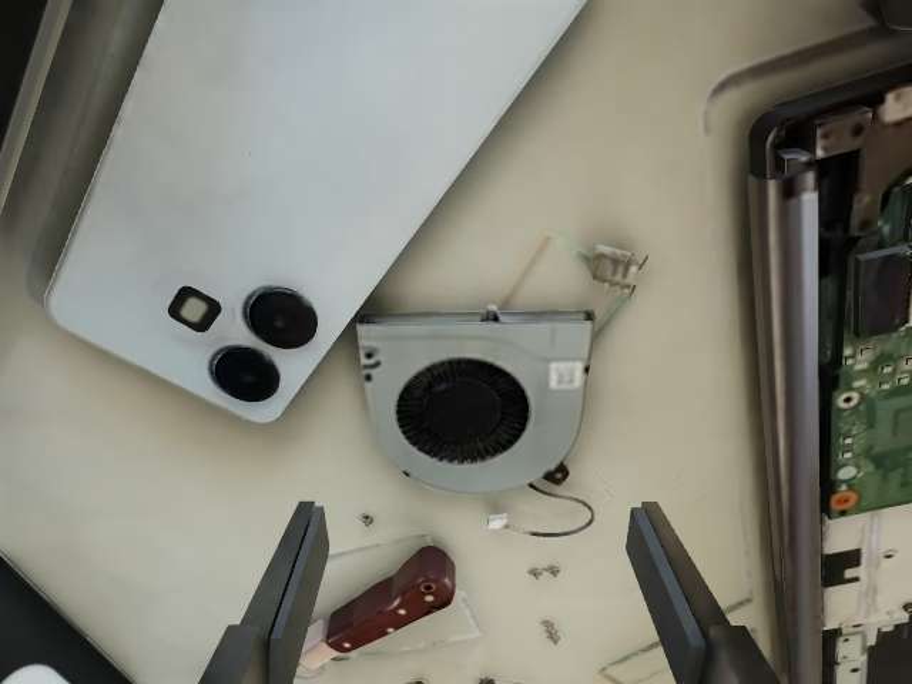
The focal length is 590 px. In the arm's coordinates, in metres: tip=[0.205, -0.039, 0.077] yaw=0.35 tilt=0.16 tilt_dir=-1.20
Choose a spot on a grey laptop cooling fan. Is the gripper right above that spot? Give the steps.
Grey laptop cooling fan: pixel (495, 405)
Going straight down, the gripper lands at: (473, 420)
Offset right in the image: about 0.007 m
Offset up in the image: about 0.006 m
Image right, in the arm's axes = (cos(yaw), sin(yaw)) = (cos(0.35), sin(0.35)) = (0.939, 0.343)
Image up, in the arm's axes = (-sin(yaw), cos(yaw)) = (-0.343, 0.939)
Move = offset right * image right + offset up * image up = 0.007 * (0.939, 0.343) + 0.006 * (-0.343, 0.939) = (0.005, 0.008) m
Goal = tip + move = (0.205, -0.039) + (0.005, 0.008) = (0.210, -0.031) m
Length of the move = sqrt(0.005^2 + 0.008^2) = 0.009 m
Lined up (within 0.02 m)? 0.009 < 0.02, so yes
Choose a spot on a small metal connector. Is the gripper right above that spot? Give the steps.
Small metal connector: pixel (614, 262)
Going straight down, the gripper lands at: (473, 420)
Offset right in the image: about 0.038 m
Offset up in the image: about 0.057 m
Image right, in the arm's axes = (cos(yaw), sin(yaw)) = (cos(0.35), sin(0.35)) = (0.939, 0.343)
Image up, in the arm's axes = (-sin(yaw), cos(yaw)) = (-0.343, 0.939)
Move = offset right * image right + offset up * image up = 0.038 * (0.939, 0.343) + 0.057 * (-0.343, 0.939) = (0.016, 0.067) m
Goal = tip + move = (0.205, -0.039) + (0.016, 0.067) = (0.221, 0.028) m
Length of the move = sqrt(0.016^2 + 0.067^2) = 0.069 m
Lined up (within 0.02 m)? 0.069 >= 0.02, so no
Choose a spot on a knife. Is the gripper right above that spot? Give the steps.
Knife: pixel (425, 576)
Going straight down, the gripper lands at: (473, 420)
Offset right in the image: about -0.017 m
Offset up in the image: about -0.069 m
Image right, in the arm's axes = (cos(yaw), sin(yaw)) = (cos(0.35), sin(0.35)) = (0.939, 0.343)
Image up, in the arm's axes = (-sin(yaw), cos(yaw)) = (-0.343, 0.939)
Move = offset right * image right + offset up * image up = -0.017 * (0.939, 0.343) + (-0.069) * (-0.343, 0.939) = (0.008, -0.071) m
Goal = tip + move = (0.205, -0.039) + (0.008, -0.071) = (0.213, -0.110) m
Length of the move = sqrt(0.008^2 + (-0.071)^2) = 0.071 m
Lined up (within 0.02 m)? 0.071 >= 0.02, so no
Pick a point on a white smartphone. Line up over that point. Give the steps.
White smartphone: pixel (375, 106)
Going straight down, the gripper lands at: (473, 420)
Offset right in the image: about -0.025 m
Offset up in the image: about 0.098 m
Image right, in the arm's axes = (cos(yaw), sin(yaw)) = (cos(0.35), sin(0.35)) = (0.939, 0.343)
Image up, in the arm's axes = (-sin(yaw), cos(yaw)) = (-0.343, 0.939)
Move = offset right * image right + offset up * image up = -0.025 * (0.939, 0.343) + 0.098 * (-0.343, 0.939) = (-0.057, 0.083) m
Goal = tip + move = (0.205, -0.039) + (-0.057, 0.083) = (0.148, 0.044) m
Length of the move = sqrt((-0.057)^2 + 0.083^2) = 0.101 m
Already lined up (within 0.02 m)? 0.101 >= 0.02, so no
